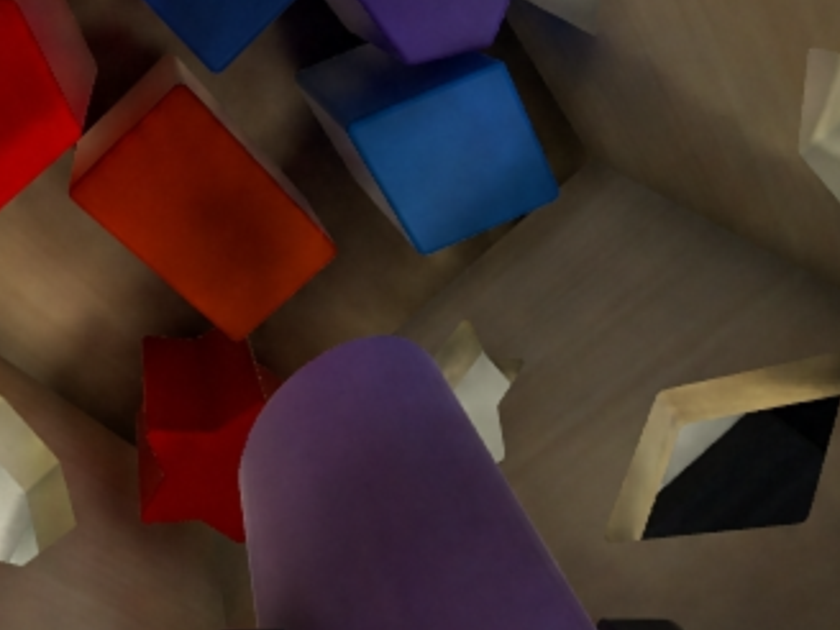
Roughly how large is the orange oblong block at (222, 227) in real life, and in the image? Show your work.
Actual span ≈ 4.4 cm
Endpoints: (107, 112), (291, 296)
Span in pixels = √((291 − 107)² + (296 − 112)²) = 260 px
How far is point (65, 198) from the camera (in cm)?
14.6
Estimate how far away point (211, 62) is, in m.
0.108
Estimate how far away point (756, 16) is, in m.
0.081
